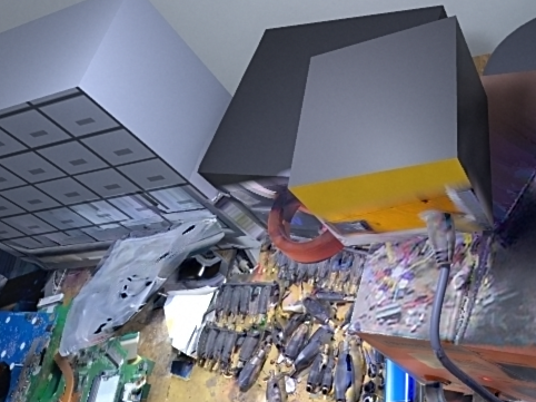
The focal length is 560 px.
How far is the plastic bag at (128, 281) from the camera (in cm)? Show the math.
Actual size ≈ 17.0 cm
Edge pixels: (70, 307), (215, 243)
Size in the image = √((215 - 70)² + (307 - 243)²) = 158 px
Depth = focal length × actual size / size in the image = 560 × 17.0 / 158 = 60.3 cm
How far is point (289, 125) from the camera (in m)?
0.482
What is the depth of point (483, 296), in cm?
30.9
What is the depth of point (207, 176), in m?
0.506
